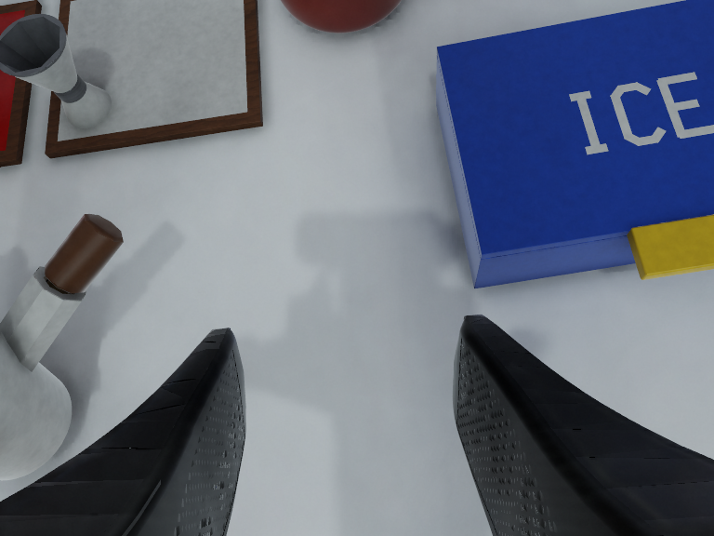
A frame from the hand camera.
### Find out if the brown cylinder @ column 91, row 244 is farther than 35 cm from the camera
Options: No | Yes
No

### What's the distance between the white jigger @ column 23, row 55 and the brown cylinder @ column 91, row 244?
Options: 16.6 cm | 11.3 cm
16.6 cm

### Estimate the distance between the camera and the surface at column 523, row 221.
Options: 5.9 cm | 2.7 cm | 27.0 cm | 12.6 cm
27.0 cm

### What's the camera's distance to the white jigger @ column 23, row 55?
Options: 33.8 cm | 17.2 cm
33.8 cm

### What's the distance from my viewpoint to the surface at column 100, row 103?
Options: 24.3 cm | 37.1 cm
37.1 cm

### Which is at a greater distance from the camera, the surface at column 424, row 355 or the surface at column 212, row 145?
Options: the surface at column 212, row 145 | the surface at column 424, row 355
the surface at column 212, row 145

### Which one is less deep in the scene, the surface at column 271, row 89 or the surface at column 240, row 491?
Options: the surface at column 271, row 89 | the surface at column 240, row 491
the surface at column 240, row 491

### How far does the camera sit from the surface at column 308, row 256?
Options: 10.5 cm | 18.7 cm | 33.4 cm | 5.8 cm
33.4 cm

